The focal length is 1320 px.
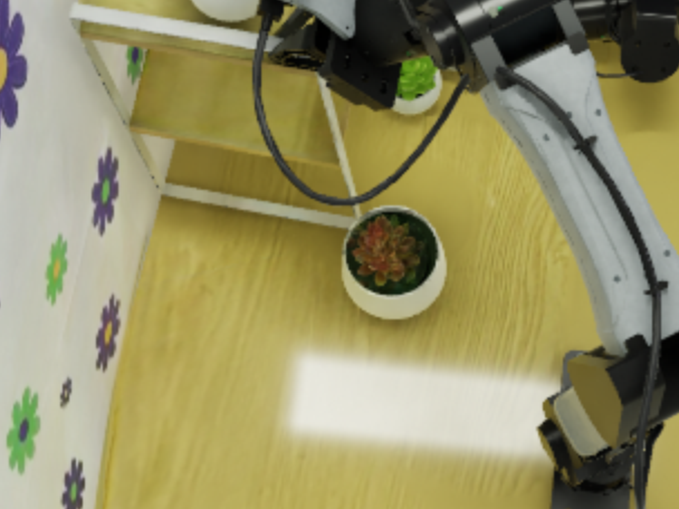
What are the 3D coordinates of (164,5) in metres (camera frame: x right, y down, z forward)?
(-0.133, -0.189, 1.011)

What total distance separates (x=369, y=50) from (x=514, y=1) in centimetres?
15.5

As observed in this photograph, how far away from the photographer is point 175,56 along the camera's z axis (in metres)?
1.184

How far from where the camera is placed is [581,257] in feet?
2.552

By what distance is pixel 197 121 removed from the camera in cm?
116.4

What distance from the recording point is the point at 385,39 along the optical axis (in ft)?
2.861

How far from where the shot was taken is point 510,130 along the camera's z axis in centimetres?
78.0

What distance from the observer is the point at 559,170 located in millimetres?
757

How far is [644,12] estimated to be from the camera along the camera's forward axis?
1165 millimetres

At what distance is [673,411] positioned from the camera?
0.825 meters

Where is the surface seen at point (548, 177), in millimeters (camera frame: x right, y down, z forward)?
(123, -45, 767)
